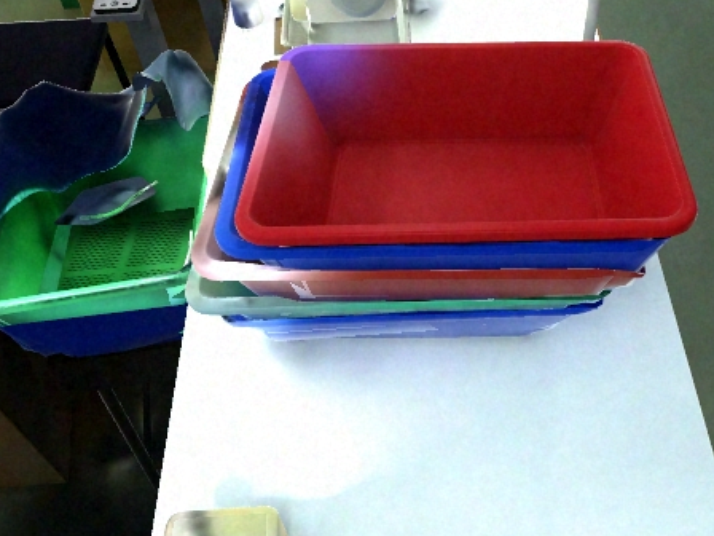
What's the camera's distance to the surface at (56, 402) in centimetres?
179
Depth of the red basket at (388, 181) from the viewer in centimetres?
94
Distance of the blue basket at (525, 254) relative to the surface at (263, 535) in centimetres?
35
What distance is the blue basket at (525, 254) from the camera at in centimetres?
76
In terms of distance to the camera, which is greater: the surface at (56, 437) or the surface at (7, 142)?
surface at (56, 437)
